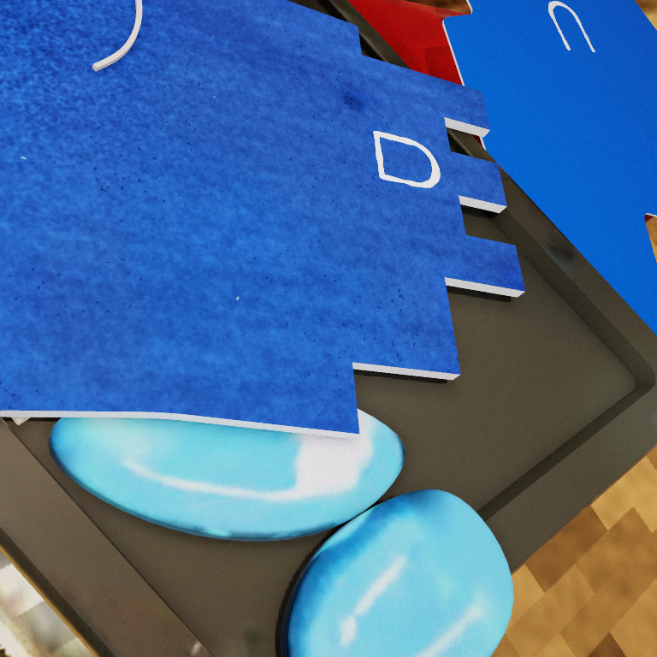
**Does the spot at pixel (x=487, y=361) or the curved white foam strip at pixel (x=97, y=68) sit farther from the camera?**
The spot at pixel (x=487, y=361).

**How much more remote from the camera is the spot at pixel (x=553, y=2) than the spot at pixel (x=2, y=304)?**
20.6in.

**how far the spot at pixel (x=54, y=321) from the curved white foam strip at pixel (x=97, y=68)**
7.8in.

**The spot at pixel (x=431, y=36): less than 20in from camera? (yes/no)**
No.

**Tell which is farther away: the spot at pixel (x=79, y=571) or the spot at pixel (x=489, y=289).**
The spot at pixel (x=489, y=289).

